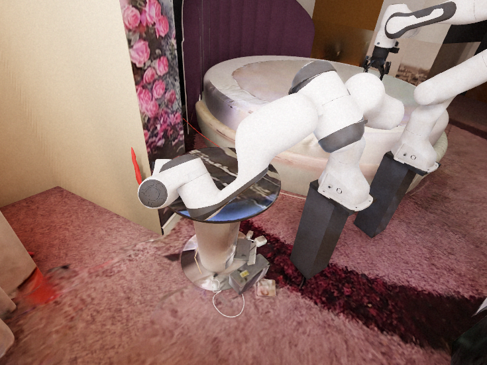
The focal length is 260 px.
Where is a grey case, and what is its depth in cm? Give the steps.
Pixel: (263, 266)
Endpoints: (232, 287), (266, 259)
Size in the image = √((266 - 232)² + (287 - 259)²) = 44 px
True size ≈ 20.8 cm
Distance = focal length · true size / size in the image = 260 · 20.8 / 44 = 122.9 cm
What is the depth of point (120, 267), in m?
1.24
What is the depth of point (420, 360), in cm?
104.0
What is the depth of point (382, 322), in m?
1.15
